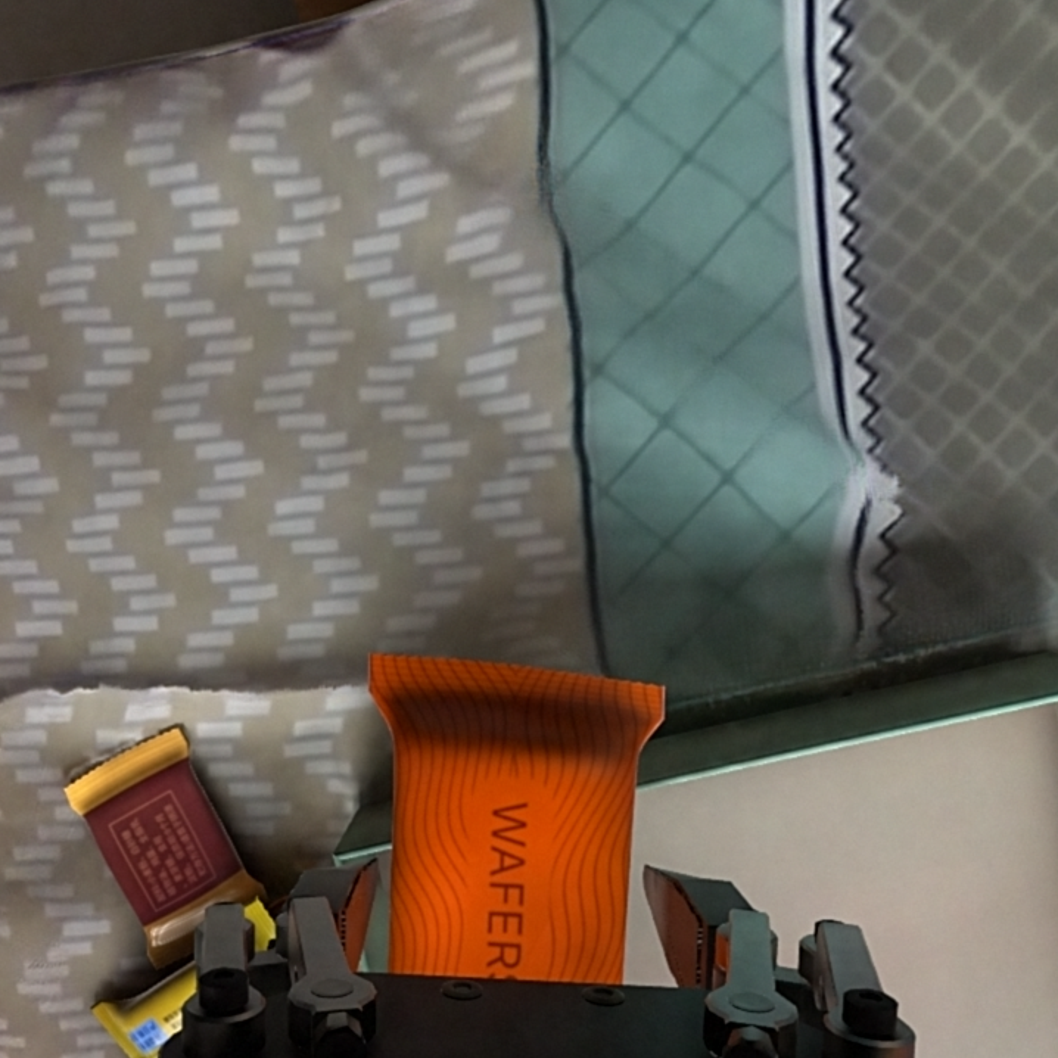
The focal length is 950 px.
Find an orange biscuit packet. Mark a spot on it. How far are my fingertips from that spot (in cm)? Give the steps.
Where the fingertips would meet: pixel (510, 871), depth ~ 23.0 cm
Orange biscuit packet: pixel (541, 792), depth ~ 20.8 cm
Forward = object depth - fingertip depth = 20.8 - 23.0 = -2.2 cm
Right of the fingertips ~ 0.5 cm
Down from the fingertips ~ -2.2 cm
Distance = sqrt(forward**2 + right**2 + down**2) = sqrt((-2.2)**2 + 0.5**2 + (-2.2)**2) = 3.2 cm
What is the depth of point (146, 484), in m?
0.305
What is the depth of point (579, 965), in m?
0.212
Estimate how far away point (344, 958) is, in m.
0.129
